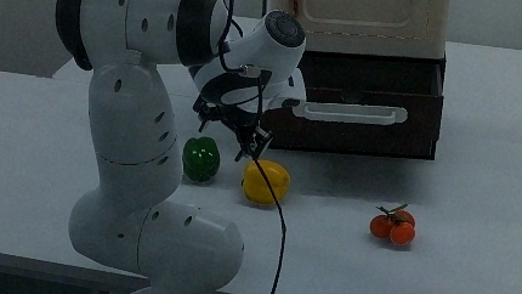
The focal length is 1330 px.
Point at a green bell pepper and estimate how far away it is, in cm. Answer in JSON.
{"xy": [200, 148], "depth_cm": 251.3}
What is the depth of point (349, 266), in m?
2.244
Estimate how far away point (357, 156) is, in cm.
264.8
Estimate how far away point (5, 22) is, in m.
3.586
